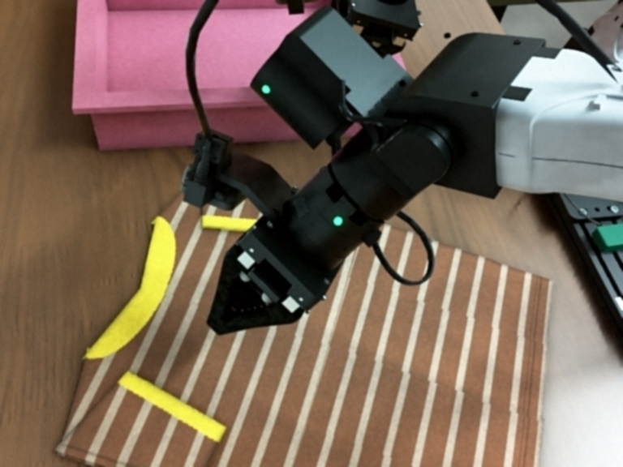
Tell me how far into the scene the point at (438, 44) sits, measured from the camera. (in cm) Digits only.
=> 88.2
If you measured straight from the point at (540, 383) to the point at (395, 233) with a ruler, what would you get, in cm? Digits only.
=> 20.9
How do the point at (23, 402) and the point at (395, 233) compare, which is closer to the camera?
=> point at (23, 402)
